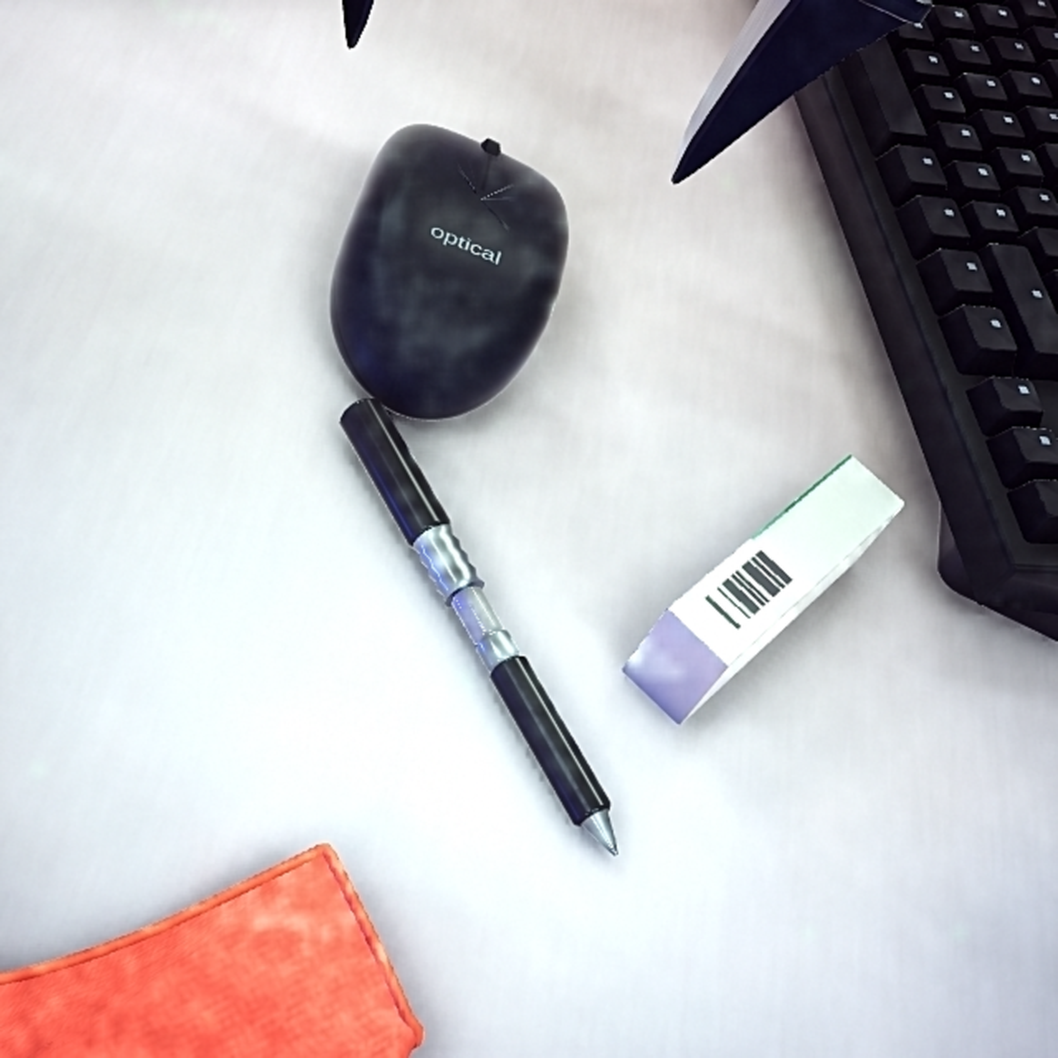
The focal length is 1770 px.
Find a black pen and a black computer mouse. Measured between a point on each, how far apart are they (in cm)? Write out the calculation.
Black pen: at (514, 690), depth ~ 41.0 cm
Black computer mouse: at (440, 293), depth ~ 44.7 cm
Offset in the image plane ~ 9.9 cm
Depth offset = 44.7 - 41.0 = 3.7 cm
Distance = sqrt(offset in the image plane**2 + depth offset**2) = sqrt(9.9**2 + 3.7**2) = 10.6 cm
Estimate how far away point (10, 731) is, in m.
0.363
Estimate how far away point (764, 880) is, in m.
0.415
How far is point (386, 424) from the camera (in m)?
0.439
